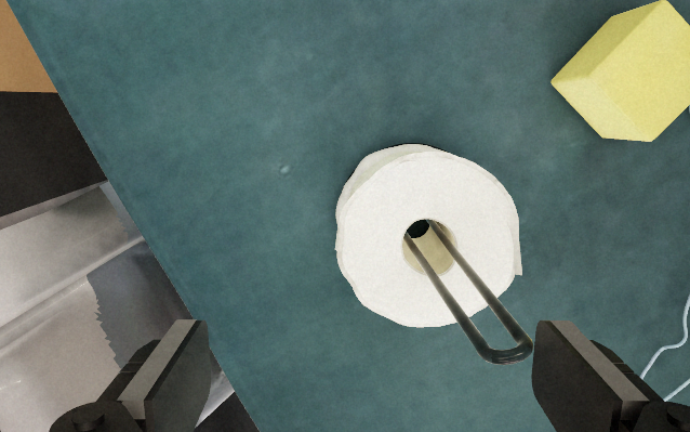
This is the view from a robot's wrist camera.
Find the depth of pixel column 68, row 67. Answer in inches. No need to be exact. 16 inches
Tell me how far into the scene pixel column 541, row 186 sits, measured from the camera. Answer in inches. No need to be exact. 18 inches
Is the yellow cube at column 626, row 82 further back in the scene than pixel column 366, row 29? no
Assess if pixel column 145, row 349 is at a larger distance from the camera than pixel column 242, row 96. no
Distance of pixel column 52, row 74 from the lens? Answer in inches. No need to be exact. 16 inches
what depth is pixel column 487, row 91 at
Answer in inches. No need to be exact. 17 inches
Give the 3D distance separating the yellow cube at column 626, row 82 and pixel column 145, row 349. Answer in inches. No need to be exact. 15 inches
